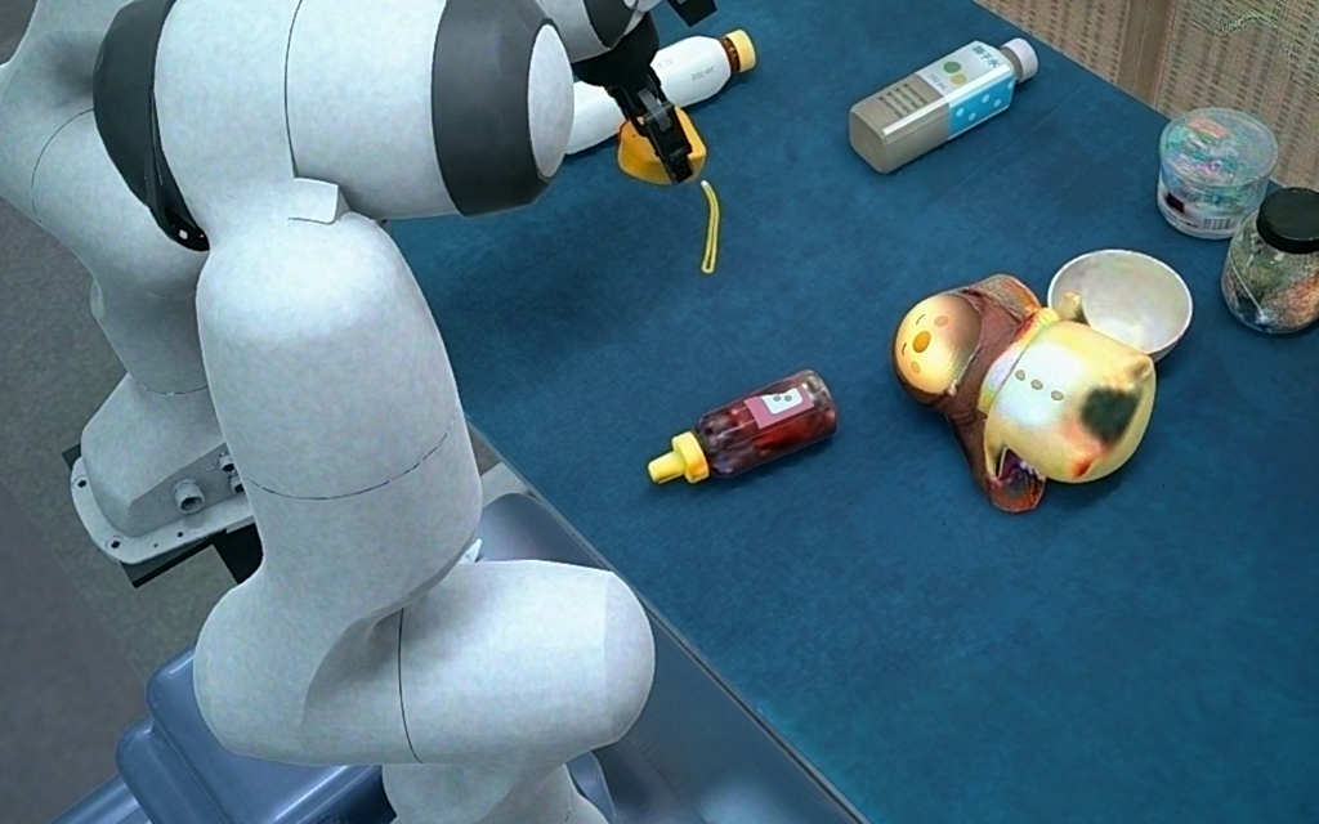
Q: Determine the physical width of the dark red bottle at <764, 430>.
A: 0.2 ft
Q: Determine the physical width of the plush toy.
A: 0.6 ft
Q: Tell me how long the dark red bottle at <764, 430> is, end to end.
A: 0.4 ft
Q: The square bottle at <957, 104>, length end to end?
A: 0.6 ft
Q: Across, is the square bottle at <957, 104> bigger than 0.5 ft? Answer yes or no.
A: No
